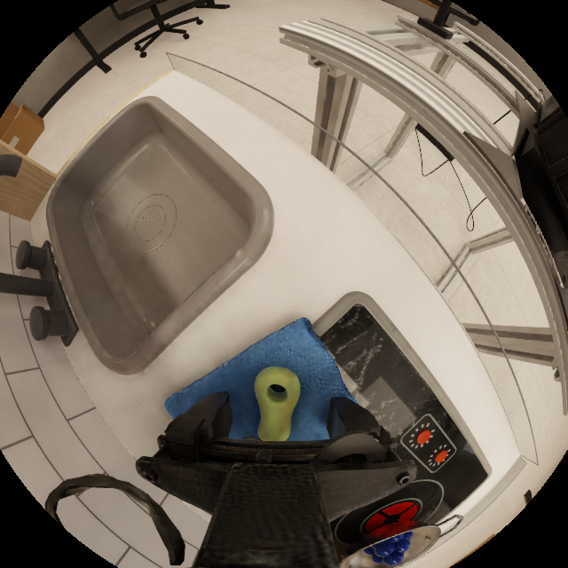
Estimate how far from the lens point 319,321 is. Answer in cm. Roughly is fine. 13 centimetres.
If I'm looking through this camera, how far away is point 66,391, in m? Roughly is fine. 0.11 metres.
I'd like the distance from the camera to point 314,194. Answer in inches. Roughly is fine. 5 inches.
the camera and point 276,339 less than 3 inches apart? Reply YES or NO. NO.
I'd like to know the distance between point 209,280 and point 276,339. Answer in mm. 51 millimetres.
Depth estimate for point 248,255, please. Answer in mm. 128 millimetres.
